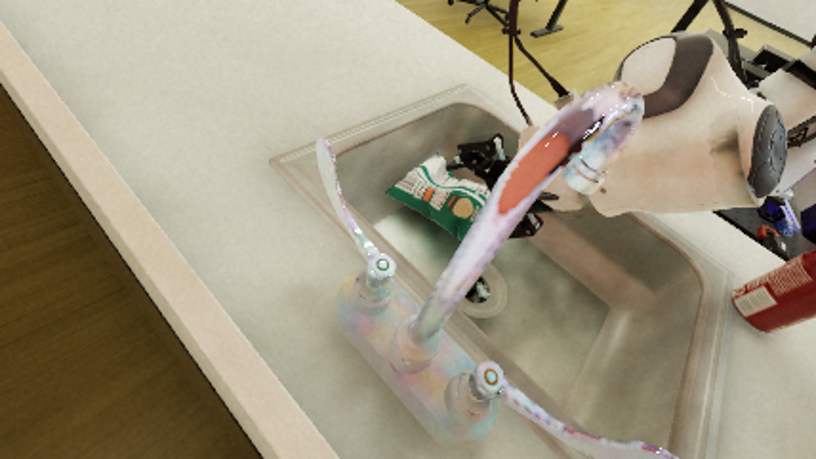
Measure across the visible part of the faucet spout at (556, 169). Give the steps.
Physical size ≈ 15.1 cm
Endpoints: (425, 301), (637, 89)
Size in the image = sqrt((637 - 425)^2 + (301 - 89)^2) = 300 px
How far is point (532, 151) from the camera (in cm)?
13.5
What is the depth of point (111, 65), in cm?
40.7
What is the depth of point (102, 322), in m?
0.958
